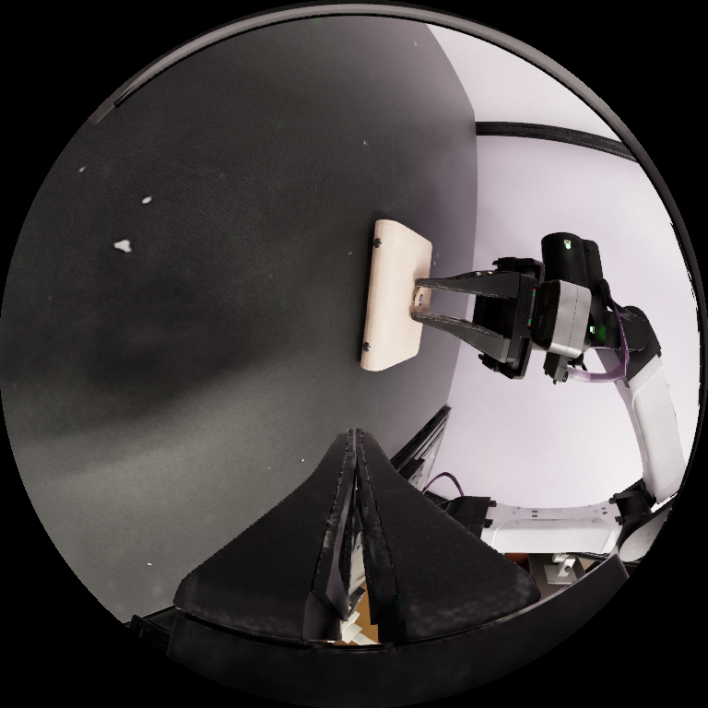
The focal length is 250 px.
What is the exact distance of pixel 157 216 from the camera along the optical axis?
0.188ft

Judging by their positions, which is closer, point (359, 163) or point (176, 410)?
point (176, 410)

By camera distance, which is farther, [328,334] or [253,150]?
[328,334]

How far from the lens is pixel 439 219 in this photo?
0.246 meters

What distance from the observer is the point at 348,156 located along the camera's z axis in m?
0.117

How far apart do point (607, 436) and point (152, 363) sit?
2.393 feet

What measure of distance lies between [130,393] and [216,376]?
4.0cm

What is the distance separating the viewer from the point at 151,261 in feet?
0.203

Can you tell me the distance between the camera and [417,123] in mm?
163

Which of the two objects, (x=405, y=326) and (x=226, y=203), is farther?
(x=405, y=326)

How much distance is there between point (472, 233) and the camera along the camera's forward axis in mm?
387

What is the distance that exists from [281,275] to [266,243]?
17 millimetres

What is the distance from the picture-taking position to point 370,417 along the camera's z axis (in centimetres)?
22.3

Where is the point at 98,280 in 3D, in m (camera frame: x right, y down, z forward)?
(-0.085, -0.024, 0.047)

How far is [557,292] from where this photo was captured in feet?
0.327

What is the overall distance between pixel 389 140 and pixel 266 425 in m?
0.223

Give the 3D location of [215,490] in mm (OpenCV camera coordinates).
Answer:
(-76, 75, 104)

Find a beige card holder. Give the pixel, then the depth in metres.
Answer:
[389, 280], 0.155 metres
